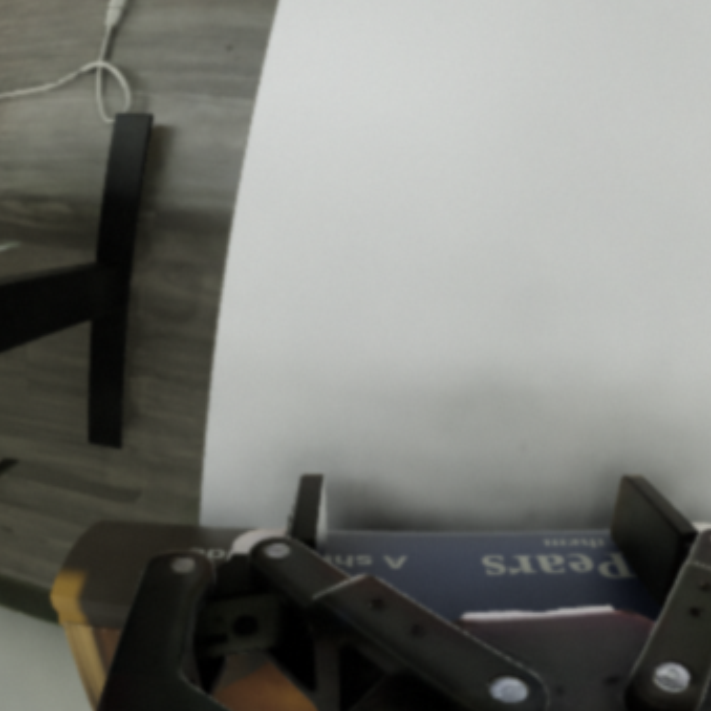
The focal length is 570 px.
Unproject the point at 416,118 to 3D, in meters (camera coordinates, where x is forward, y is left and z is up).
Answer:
(0.144, -0.016, 0.063)

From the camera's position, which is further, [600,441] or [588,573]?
[600,441]

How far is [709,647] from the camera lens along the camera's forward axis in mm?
69

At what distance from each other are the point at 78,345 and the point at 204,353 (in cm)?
27.0

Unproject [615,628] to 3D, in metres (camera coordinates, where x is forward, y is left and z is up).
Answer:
(0.085, -0.046, -0.047)

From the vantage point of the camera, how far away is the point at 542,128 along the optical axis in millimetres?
143

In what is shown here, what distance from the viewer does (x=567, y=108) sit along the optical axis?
0.141 meters

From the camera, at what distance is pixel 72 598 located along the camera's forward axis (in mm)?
131

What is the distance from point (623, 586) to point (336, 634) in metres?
0.091

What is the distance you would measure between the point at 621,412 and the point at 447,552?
67 millimetres

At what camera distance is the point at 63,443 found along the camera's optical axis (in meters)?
1.104

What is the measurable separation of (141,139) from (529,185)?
929 mm

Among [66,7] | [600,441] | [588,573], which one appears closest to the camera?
[588,573]

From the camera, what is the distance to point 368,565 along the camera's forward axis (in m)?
0.144

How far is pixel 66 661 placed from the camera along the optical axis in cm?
99.1

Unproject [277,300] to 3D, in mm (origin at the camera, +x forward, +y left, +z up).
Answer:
(155, 21, 15)

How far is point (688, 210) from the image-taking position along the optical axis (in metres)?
0.145

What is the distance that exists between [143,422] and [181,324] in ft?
0.714

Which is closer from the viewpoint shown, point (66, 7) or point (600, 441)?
point (600, 441)

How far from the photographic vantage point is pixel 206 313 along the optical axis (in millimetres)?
1039

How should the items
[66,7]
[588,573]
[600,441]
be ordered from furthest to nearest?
1. [66,7]
2. [600,441]
3. [588,573]

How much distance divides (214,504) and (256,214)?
8.7cm

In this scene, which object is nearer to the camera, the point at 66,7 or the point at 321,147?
the point at 321,147
